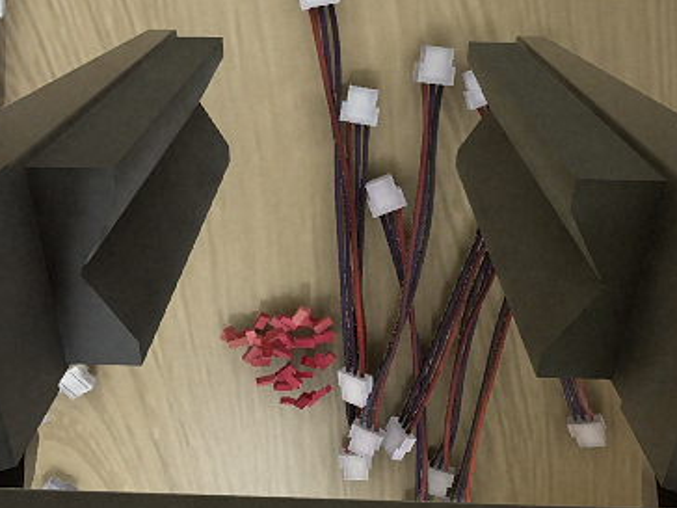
Q1. How far from the tips of my gripper is the wire assembly at (402, 440)?
A1. Close to 12.6 cm.

Q2. What translation of the gripper, in its own frame, lands the fingertips on the surface at (558, 4)?
A2. The surface at (558, 4) is 5.6 cm right, 0.5 cm up and 7.6 cm forward.

Q3. Still short of the surface at (508, 482) after the jaws advance 11 cm straight ahead? (yes/no)
A3. No

Q4. If you want to line up with the surface at (508, 482), is it a left or a right move?
A4. Easy: right.

